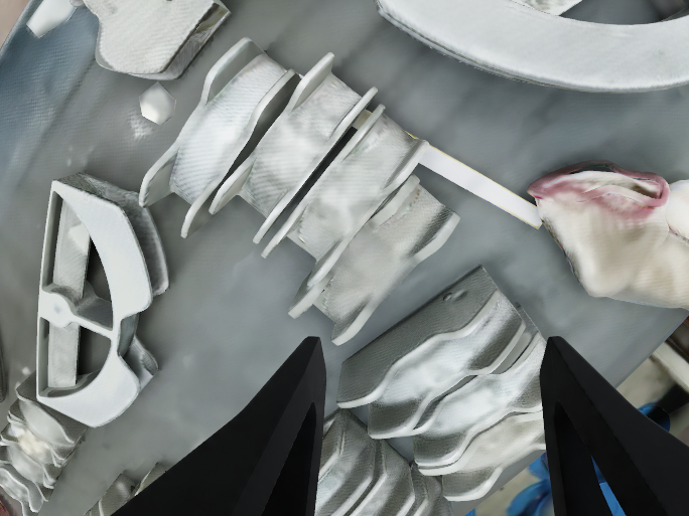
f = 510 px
- What distance along the pointing axis separates the jaws from point (x=682, y=240)? Use a full sentence.
- Counting only the direction the gripper points, point (x=682, y=240) is ahead of the jaw tips by 13.4 centimetres.
- What distance along the pointing axis separates the jaws from the short former at (x=384, y=166)? Use a full sentence.
- Counting only the direction the gripper points, the short former at (x=384, y=166) is ahead of the jaw tips by 13.2 centimetres.
- What distance along the pointing axis separates the jaws from the work glove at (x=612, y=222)? Use a full sentence.
- Counting only the direction the gripper points, the work glove is ahead of the jaw tips by 12.9 centimetres.
- What distance along the pointing axis separates the jaws from point (x=397, y=5)? Use a full sentence.
- Counting only the direction the gripper points, point (x=397, y=5) is ahead of the jaw tips by 12.3 centimetres.
- What distance along the pointing axis separates the jaws from point (x=135, y=369)? Use a full sentence.
- Counting only the direction the gripper points, point (x=135, y=369) is ahead of the jaw tips by 10.5 centimetres.
- Is the short former at (x=384, y=166) rightward of where the gripper currently is? (yes/no)
- No.
- Is point (x=397, y=5) left or right of the gripper, and by how much? Use a full sentence.
- The TCP must translate sideways to align with point (x=397, y=5), by 1.1 centimetres to the left.
